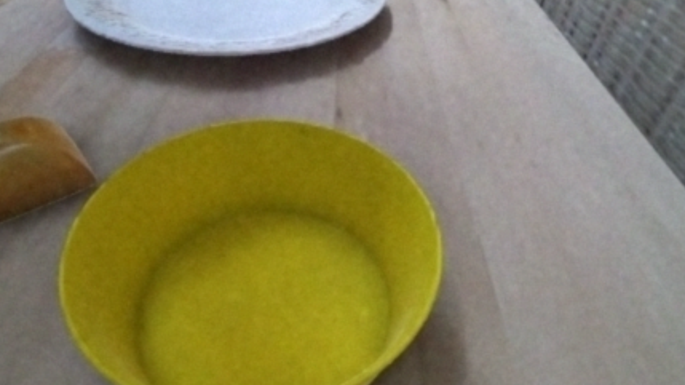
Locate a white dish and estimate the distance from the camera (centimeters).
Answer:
[149,8], 35.6 centimeters

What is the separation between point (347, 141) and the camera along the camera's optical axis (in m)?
0.186

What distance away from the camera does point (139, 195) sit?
170mm

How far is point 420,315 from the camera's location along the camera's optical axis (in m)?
0.129

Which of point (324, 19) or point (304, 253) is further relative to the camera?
point (324, 19)

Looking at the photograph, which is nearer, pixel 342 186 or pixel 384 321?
pixel 384 321

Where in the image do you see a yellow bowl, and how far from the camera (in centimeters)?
[240,312], 17.3 centimeters

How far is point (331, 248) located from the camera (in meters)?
0.197

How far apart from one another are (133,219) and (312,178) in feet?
0.240

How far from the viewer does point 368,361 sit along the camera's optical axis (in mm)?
163

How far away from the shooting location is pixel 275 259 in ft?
0.627

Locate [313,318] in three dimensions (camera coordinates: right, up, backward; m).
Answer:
(-0.011, -0.046, -0.173)

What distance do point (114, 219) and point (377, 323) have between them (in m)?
0.101

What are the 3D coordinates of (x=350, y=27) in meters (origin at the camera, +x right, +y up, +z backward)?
(0.005, 0.116, -0.317)

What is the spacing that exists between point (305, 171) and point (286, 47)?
126mm

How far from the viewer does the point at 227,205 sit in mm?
204

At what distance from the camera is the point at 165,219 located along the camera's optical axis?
185 millimetres

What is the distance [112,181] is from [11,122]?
9.6 cm

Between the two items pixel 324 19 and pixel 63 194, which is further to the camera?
pixel 324 19
